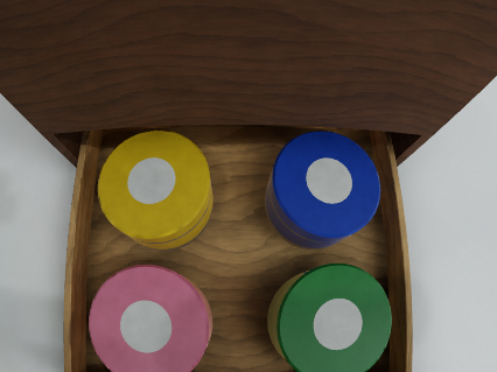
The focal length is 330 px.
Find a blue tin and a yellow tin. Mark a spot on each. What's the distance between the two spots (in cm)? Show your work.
Blue tin: at (300, 206), depth ≈ 10.1 cm
Yellow tin: at (173, 194), depth ≈ 10.2 cm
Difference across the image ≈ 4.0 cm
Depth difference = 10.2 - 10.1 = 0.1 cm
Straight-line distance = sqrt(difference across the image^2 + depth difference^2) = sqrt(4.0^2 + 0.1^2) = 4.0 cm
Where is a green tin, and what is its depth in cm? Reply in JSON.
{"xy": [328, 300], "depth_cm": 9.3}
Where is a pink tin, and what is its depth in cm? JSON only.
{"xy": [147, 328], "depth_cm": 9.1}
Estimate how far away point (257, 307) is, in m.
0.119
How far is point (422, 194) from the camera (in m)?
0.144
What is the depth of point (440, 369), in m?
0.122
